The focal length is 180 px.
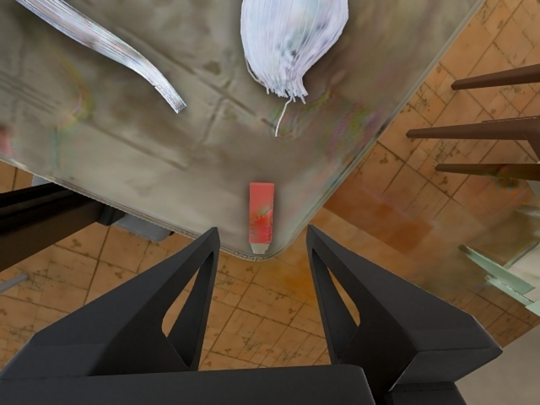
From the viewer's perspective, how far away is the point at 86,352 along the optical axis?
0.036 metres

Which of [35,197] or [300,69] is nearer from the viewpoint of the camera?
[300,69]

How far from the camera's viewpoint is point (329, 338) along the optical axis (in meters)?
0.083

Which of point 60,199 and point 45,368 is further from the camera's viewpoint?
point 60,199

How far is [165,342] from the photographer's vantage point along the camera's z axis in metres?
0.057

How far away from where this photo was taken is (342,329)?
0.270 ft

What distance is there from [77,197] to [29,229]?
124 mm

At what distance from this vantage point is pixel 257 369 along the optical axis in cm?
3.3

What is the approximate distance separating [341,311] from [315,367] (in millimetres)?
62

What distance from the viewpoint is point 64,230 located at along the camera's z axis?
1.525ft

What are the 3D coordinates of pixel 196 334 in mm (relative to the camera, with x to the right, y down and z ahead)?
(-33, 59, 81)

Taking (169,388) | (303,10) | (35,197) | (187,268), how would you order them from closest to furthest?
(169,388)
(187,268)
(303,10)
(35,197)

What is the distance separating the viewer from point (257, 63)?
0.144 m

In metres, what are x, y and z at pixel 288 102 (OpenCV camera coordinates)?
(0.016, -0.090, 0.163)

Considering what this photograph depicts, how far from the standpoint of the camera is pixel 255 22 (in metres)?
0.132

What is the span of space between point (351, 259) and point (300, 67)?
15.4 cm

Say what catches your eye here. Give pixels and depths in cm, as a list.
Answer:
- red rectangular block [262, 200]: 18.7 cm

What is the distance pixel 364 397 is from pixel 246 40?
193 millimetres
